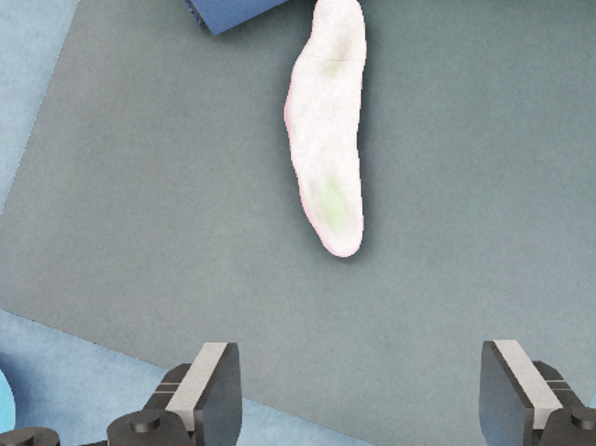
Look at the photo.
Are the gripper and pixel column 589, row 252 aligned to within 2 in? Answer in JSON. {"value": false}
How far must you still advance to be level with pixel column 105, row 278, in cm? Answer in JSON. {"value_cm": 12.2}
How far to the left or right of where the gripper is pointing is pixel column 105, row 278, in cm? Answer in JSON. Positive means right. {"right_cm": -10.1}
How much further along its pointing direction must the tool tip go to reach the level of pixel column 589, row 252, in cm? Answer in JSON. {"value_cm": 12.4}
